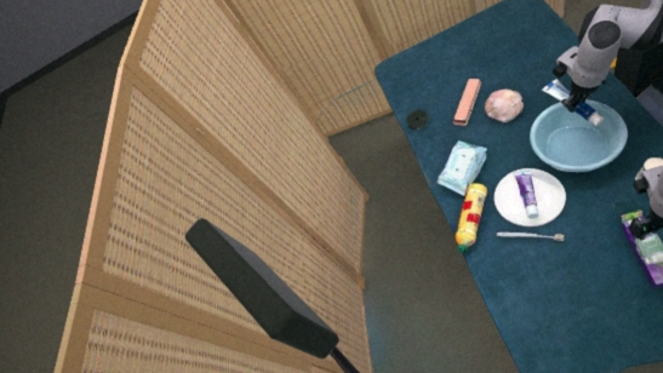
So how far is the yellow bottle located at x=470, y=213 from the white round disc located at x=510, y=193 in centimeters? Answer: 15
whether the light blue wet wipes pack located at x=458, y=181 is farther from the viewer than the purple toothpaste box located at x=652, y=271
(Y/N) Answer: Y
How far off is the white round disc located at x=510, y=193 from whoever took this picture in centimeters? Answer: 149
